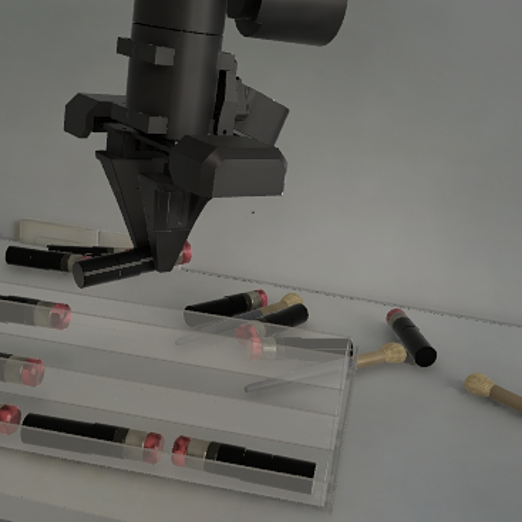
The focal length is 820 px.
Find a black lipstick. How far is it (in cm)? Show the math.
Location: (46, 424)
Opposite edges: (24, 418), (89, 430)
Span in the image = sqrt((89 - 24)**2 + (430 - 418)**2) = 66 px
True span ~ 3.9 cm
Depth = focal length * true span / span in the image = 820 * 3.9 / 66 = 48.5 cm
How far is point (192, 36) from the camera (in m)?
0.491
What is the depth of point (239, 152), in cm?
46.3
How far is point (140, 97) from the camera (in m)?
0.505
